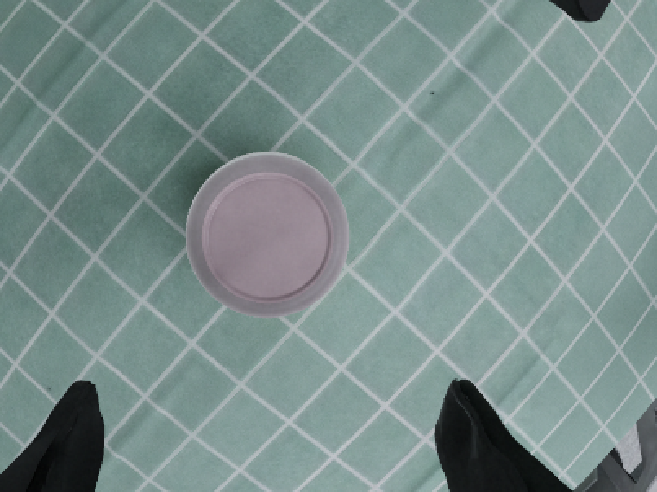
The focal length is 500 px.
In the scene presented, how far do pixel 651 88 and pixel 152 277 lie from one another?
37.5 cm

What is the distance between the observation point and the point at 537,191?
0.30m

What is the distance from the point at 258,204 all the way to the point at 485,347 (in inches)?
8.04

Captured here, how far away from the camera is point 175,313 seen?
0.915 ft

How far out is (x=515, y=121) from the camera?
11.66 inches

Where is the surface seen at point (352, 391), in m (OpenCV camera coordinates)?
(0.016, 0.090, 0.297)

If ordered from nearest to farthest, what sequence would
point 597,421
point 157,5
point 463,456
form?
1. point 463,456
2. point 157,5
3. point 597,421

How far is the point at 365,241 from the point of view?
28.8cm

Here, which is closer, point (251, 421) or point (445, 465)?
point (445, 465)

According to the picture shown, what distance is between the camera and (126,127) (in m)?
0.27

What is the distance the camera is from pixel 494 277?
30.2 cm

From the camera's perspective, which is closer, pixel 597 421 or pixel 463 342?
pixel 463 342

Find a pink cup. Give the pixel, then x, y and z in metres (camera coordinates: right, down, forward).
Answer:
(250, 207), at (-0.026, -0.013, 0.164)

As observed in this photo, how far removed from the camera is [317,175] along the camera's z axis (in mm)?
167

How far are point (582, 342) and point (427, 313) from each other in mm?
124

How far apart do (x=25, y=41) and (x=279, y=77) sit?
0.17 meters

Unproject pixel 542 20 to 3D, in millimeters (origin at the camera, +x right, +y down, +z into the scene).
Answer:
(148, -152, 293)

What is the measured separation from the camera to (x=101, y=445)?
125 millimetres
